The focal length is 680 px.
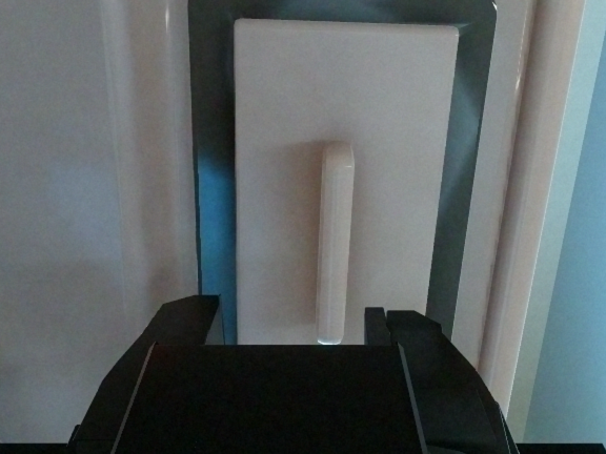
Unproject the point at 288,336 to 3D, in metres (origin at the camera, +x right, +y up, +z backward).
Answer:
(-0.004, -0.029, -0.182)

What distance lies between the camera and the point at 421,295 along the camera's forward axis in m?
0.176

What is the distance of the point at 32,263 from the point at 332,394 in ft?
0.392

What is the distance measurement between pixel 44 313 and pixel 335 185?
0.261ft

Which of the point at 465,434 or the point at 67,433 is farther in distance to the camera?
the point at 67,433

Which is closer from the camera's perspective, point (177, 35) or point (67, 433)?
point (177, 35)

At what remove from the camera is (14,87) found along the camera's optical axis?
5.73 inches

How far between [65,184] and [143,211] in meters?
0.018

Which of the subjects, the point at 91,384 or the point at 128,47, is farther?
the point at 91,384

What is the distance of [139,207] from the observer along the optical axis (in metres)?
0.159

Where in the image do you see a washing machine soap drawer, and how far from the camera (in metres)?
(310, 178), 0.163 metres

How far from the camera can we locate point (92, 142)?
0.150 m

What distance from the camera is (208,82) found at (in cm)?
15.9

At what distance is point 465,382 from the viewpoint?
4.46 inches

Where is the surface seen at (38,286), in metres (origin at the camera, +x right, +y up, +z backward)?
(-0.064, -0.014, -0.165)

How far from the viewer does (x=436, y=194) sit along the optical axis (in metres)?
0.165

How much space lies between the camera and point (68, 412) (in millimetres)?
181
